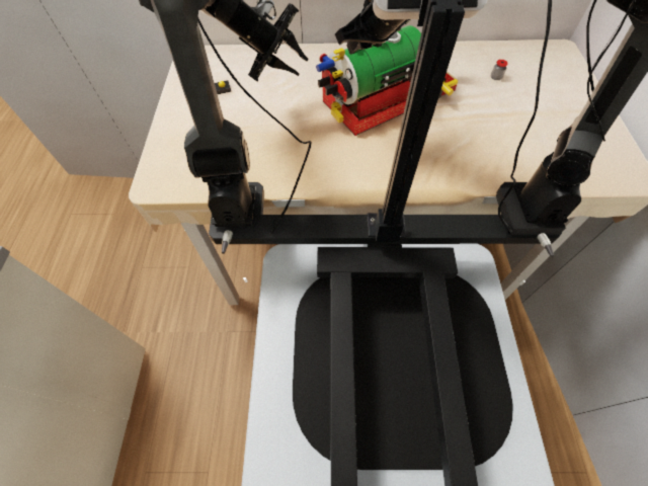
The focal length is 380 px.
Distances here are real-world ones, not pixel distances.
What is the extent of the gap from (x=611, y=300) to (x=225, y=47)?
133.0 centimetres

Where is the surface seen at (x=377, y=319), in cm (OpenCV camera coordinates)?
(11.3, 16.2, 80.3)

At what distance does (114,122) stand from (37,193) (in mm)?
640

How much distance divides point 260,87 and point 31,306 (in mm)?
780

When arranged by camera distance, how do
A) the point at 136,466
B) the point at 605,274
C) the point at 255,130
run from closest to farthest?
the point at 255,130, the point at 605,274, the point at 136,466

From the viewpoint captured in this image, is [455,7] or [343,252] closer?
[455,7]

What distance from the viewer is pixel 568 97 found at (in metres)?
1.01

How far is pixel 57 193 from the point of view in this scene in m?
1.81

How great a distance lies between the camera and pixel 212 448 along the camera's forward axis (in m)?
1.25

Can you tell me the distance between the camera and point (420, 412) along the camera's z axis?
70.8 centimetres

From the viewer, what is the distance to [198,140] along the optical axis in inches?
23.67

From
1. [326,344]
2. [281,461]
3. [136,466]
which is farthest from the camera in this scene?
[136,466]

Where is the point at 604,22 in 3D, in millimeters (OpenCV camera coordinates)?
(754, -591, 1017)

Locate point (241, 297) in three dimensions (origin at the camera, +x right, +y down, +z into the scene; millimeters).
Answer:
(-332, 218, 1524)

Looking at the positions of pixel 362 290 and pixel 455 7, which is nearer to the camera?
pixel 455 7

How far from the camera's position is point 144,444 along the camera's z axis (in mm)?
1253

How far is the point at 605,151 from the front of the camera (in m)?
0.90

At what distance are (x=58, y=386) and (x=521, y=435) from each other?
3.496 feet

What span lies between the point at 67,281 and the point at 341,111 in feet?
4.47

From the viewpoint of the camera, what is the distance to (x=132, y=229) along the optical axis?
170.2 centimetres

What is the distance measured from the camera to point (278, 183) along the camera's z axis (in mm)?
864

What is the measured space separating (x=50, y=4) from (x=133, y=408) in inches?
51.91

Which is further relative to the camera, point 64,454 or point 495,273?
point 64,454
